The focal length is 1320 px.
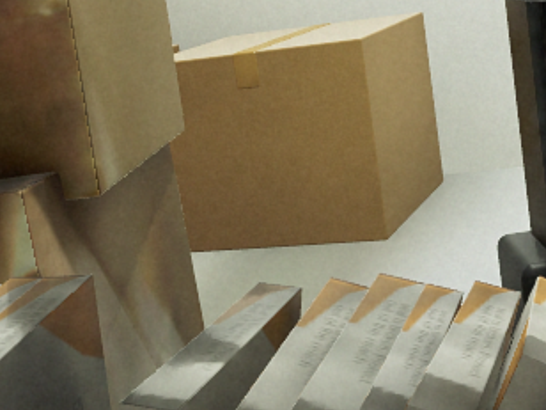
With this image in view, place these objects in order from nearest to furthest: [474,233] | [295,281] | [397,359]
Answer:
[397,359] → [295,281] → [474,233]

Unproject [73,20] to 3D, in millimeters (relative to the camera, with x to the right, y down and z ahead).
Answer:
(-204, -189, 1342)

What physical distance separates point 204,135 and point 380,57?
36.8 centimetres

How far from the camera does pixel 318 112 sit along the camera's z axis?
245.2 centimetres

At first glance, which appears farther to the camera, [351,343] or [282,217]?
[282,217]

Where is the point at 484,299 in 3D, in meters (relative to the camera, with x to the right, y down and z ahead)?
(0.072, 0.032, 0.452)

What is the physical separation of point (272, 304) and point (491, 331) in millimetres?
96

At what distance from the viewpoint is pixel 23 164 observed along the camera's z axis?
4.514 ft

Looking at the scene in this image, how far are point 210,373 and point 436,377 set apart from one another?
0.253ft

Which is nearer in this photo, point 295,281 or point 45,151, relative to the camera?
point 45,151

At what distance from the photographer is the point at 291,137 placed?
2480mm

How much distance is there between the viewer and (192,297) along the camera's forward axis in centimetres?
173.7

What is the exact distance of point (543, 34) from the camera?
1.014 meters

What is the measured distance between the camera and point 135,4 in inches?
62.62

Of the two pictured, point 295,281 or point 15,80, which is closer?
point 15,80

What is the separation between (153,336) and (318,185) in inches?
37.69

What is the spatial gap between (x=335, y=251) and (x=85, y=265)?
1.082 metres

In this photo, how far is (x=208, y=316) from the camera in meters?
2.126

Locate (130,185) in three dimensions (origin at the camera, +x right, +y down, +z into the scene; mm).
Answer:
(-170, -23, 1564)

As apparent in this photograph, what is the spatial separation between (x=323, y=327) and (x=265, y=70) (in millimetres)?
2039

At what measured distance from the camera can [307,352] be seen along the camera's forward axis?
42.4 centimetres

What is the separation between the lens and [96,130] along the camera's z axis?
138.1 cm

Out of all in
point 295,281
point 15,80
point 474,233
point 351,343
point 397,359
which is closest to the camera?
point 397,359
